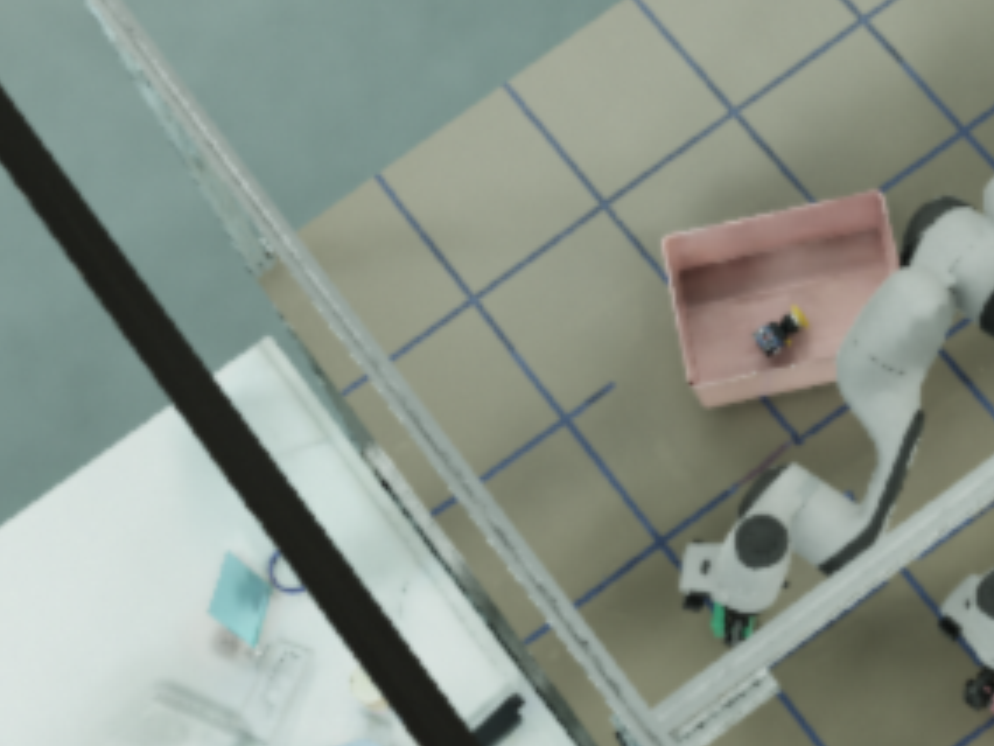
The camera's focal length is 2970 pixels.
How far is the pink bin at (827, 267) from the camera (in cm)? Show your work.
Actual span ~ 25.7 cm
Opposite edges: (769, 213), (807, 388)
Span in pixels = sqrt((807 - 769)**2 + (388 - 213)**2) = 179 px
Depth = focal length * actual span / span in pixels = 2970 * 25.7 / 179 = 426.4 cm
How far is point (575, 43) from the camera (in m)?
4.49
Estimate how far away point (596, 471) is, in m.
4.21
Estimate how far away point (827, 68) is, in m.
4.40
